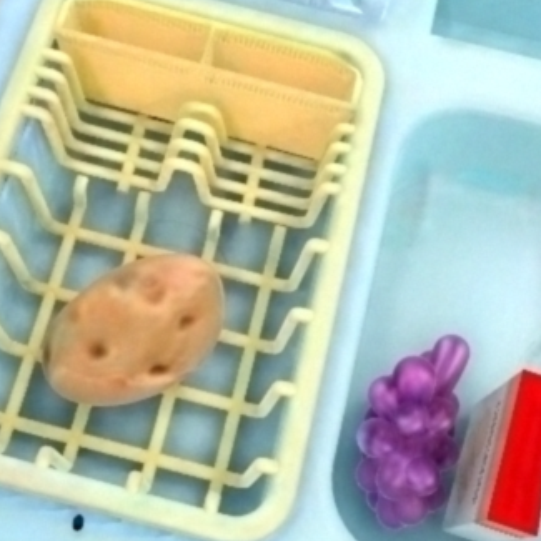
d(the purple grapes located at (402,443), the yellow dish rack located at (112,44)):
173 mm
d(point (322,307), point (37,382)):
117 mm
d(point (340,160), point (520,511)):
159 mm
d(point (446,120), point (187,345)):
126 mm
